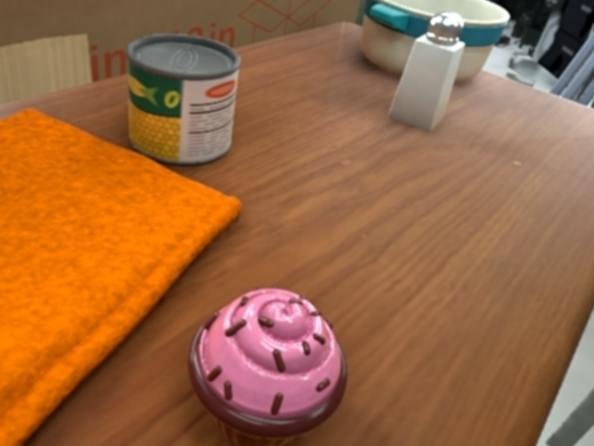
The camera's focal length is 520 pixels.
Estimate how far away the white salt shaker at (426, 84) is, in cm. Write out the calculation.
Actual size ≈ 8.2 cm
Edge pixels: (412, 125), (453, 13)
Size in pixels = √((453 − 412)² + (125 − 13)²) = 119 px
Depth = focal length × actual size ÷ size in pixels = 520 × 8.2 ÷ 119 = 35.8 cm
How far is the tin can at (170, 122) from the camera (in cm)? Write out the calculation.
Actual size ≈ 6.0 cm
Edge pixels: (129, 118), (231, 129)
Size in pixels = √((231 − 129)² + (129 − 118)²) = 103 px
Depth = focal length × actual size ÷ size in pixels = 520 × 6.0 ÷ 103 = 30.3 cm
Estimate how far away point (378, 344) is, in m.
0.22
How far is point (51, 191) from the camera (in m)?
0.25
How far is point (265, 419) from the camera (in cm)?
14.8
